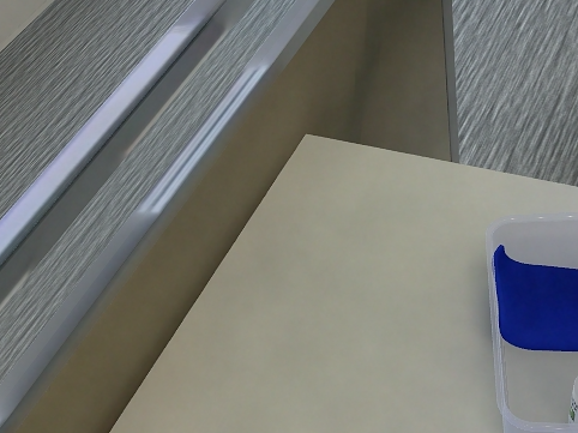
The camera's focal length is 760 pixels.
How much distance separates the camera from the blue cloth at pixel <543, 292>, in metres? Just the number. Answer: 0.81
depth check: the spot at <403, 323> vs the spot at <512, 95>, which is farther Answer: spot at <512, 95>
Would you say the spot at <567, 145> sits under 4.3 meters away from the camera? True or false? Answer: True
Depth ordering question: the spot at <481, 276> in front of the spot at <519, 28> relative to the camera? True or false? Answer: True
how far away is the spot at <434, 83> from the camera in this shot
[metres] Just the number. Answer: 1.57
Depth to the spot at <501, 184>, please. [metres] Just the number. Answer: 0.96
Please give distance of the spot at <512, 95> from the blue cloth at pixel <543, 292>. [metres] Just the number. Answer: 1.43
